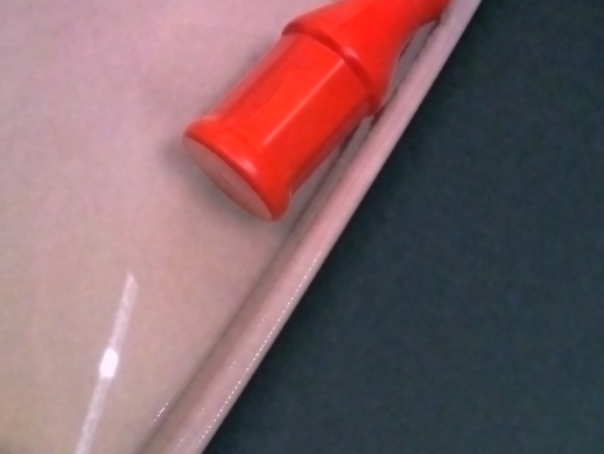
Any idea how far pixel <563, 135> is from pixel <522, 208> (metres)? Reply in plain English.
Pixel <563, 135> and pixel <522, 208> are 0.022 meters apart.
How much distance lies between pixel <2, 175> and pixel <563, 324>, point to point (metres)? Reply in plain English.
The real-world distance between pixel <2, 175> and pixel <563, 324> is approximately 0.139 meters.
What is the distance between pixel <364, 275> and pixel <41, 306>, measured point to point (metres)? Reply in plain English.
Measured point to point, pixel <364, 275> and pixel <41, 306> are 0.077 meters apart.
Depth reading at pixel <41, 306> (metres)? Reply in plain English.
Pixel <41, 306> appears at a camera distance of 0.155 meters.
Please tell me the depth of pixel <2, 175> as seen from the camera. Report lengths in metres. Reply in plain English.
The camera sees pixel <2, 175> at a depth of 0.165 meters.
